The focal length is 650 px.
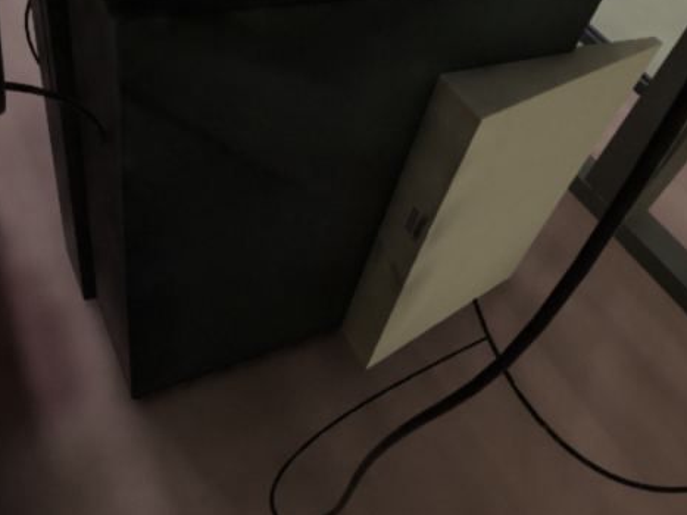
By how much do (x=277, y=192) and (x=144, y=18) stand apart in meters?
0.21

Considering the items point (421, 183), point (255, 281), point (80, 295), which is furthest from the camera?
point (80, 295)

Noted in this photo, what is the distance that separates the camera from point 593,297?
0.98 m

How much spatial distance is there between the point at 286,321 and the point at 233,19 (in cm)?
40.8

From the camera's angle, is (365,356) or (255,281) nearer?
(255,281)

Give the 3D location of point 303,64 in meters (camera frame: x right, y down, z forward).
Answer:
(-0.029, -0.138, 0.466)

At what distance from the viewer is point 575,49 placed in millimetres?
631

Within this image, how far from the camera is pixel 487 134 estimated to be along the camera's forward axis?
551 mm

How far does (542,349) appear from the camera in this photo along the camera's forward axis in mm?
893

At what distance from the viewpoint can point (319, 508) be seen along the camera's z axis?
68.8cm

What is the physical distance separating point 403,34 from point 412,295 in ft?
1.03

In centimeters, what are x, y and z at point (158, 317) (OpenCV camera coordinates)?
(-17.6, 5.7, 61.4)

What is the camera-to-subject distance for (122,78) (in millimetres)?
400

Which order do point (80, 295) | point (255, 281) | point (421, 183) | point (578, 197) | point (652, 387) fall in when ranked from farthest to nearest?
point (578, 197), point (652, 387), point (80, 295), point (255, 281), point (421, 183)

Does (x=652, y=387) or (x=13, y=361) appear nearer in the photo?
(x=13, y=361)

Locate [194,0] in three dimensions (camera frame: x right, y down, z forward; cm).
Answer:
(-9.2, -15.9, 40.1)

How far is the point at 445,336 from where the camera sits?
0.87 m

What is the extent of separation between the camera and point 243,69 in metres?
0.44

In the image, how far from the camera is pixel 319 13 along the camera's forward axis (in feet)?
1.44

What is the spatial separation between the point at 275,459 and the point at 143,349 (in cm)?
19.2

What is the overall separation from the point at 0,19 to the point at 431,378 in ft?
3.07

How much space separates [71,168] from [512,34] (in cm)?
42.3

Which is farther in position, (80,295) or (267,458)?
(80,295)
